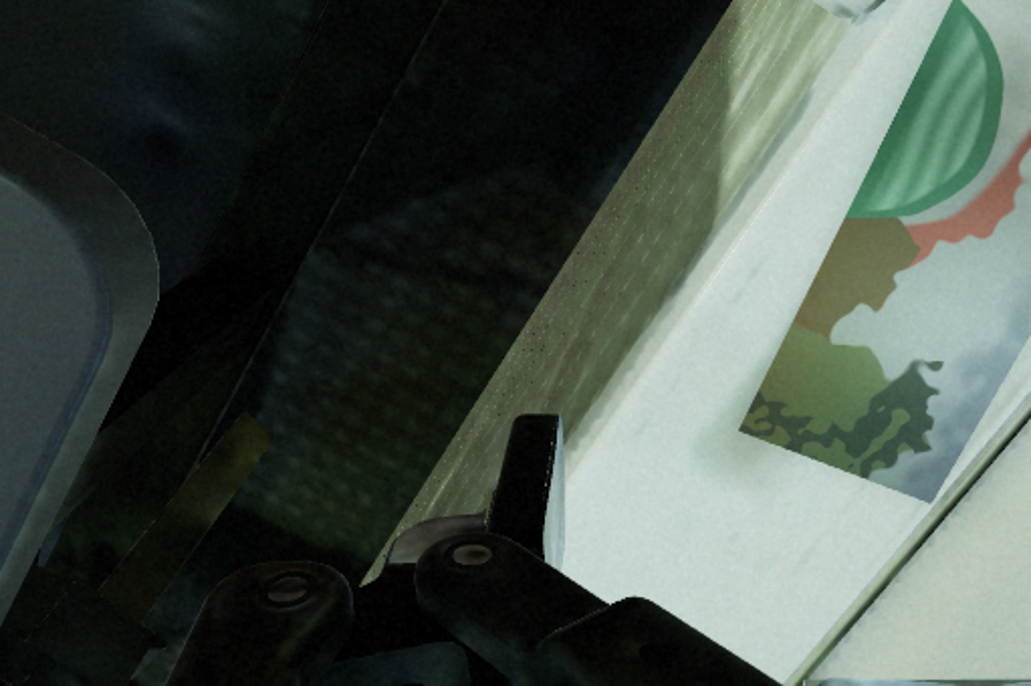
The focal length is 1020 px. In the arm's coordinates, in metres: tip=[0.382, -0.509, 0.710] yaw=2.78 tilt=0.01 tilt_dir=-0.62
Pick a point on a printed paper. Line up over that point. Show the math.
Printed paper: pixel (985, 216)
Spot straight below the gripper: (675, 55)
Offset right in the picture ≈ 0.081 m
Offset up in the picture ≈ -0.002 m
Picture right, in the arm's axes = (cos(yaw), sin(yaw)) = (cos(2.78), sin(2.78)) = (-0.935, 0.354)
Picture up, in the arm's axes = (-sin(yaw), cos(yaw)) = (-0.354, -0.935)
Move = offset right · picture right + offset up · picture up = 0.081 · (-0.935, 0.354) + (-0.002) · (-0.354, -0.935) = (-0.075, 0.031) m
New position = tip + move = (0.382, -0.509) + (-0.075, 0.031) = (0.307, -0.478) m
Length of the move = √((-0.075)² + 0.031²) = 0.081 m
Lined up to begin with (within 0.02 m)? 0.081 ≥ 0.02, so no
